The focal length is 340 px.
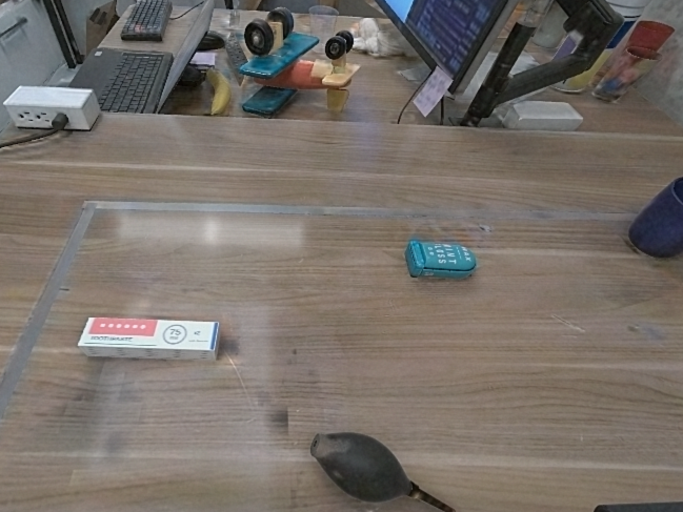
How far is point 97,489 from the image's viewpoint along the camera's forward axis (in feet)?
0.83

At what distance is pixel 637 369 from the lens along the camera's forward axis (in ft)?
1.60

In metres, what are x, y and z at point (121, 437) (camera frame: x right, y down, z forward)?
(-0.220, 0.180, 0.284)

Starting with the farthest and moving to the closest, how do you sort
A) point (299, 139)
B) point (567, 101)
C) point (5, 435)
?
1. point (567, 101)
2. point (299, 139)
3. point (5, 435)

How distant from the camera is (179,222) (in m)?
0.48

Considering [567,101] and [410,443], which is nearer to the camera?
[410,443]

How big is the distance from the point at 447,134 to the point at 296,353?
1.905ft

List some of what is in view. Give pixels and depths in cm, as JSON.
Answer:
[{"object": "black air blower", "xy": [366, 469], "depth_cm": 28.4}, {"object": "toothpaste box", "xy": [101, 335], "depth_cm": 31.5}, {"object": "teal floss container", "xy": [435, 253], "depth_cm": 49.9}, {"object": "toy aeroplane", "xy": [268, 70], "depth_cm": 72.4}, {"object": "laptop", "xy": [134, 84], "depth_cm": 75.2}, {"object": "white power outlet box", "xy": [78, 108], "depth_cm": 53.9}]

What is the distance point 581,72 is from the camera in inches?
36.18

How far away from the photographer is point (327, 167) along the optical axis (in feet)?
2.08

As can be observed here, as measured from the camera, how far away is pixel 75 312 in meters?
0.35

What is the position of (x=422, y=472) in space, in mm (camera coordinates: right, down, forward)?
(69, 212, 344)

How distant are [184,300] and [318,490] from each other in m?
0.26

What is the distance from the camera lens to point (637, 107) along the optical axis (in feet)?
3.61

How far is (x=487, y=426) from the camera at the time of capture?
39.3cm

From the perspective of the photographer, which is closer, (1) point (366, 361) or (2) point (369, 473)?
(2) point (369, 473)

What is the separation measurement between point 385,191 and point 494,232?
17.5 centimetres

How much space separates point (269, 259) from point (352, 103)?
564mm
